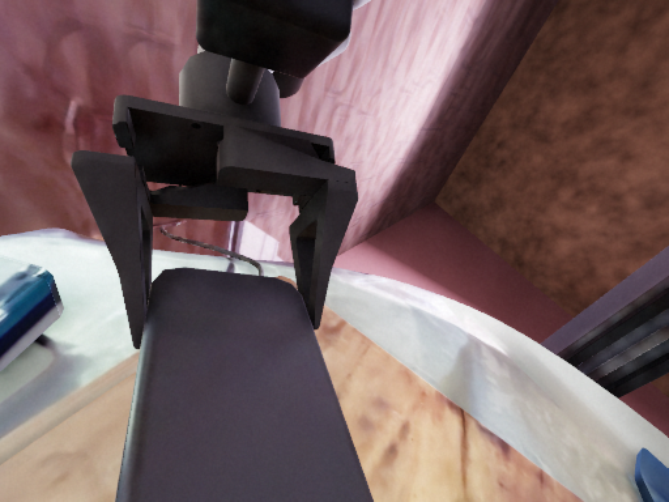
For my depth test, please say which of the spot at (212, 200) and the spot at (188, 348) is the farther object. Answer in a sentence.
The spot at (212, 200) is further away.

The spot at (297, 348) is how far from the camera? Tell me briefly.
Roughly 5.5 inches.

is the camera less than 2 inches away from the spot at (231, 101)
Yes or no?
No

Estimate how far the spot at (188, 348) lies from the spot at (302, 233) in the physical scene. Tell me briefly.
About 3.6 inches apart.

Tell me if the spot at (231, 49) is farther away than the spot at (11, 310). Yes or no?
No

